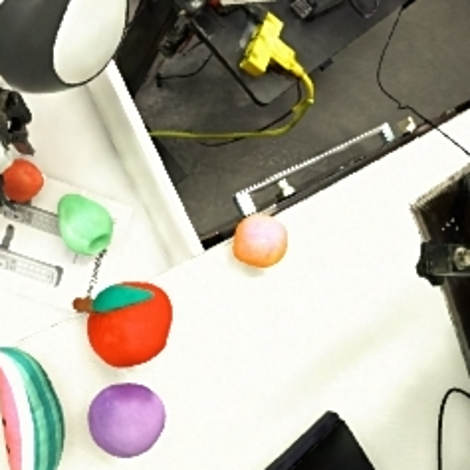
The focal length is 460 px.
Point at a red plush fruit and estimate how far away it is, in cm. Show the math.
Location: (143, 318)
Edges: (88, 338), (172, 307)
Size in pixels = √((172 - 88)² + (338 - 307)²) = 90 px
Actual size ≈ 7.3 cm
Depth = focal length × actual size / size in pixels = 460 × 7.3 / 90 = 37.3 cm
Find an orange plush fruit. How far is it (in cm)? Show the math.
Location: (262, 242)
Edges: (234, 240), (287, 240)
Size in pixels = 287 - 234 = 53 px
Actual size ≈ 5.1 cm
Depth = focal length × actual size / size in pixels = 460 × 5.1 / 53 = 44.3 cm
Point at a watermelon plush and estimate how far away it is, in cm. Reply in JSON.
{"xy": [34, 425], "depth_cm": 31.8}
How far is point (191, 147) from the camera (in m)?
1.46
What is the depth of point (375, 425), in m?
0.47
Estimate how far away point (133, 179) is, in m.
0.60
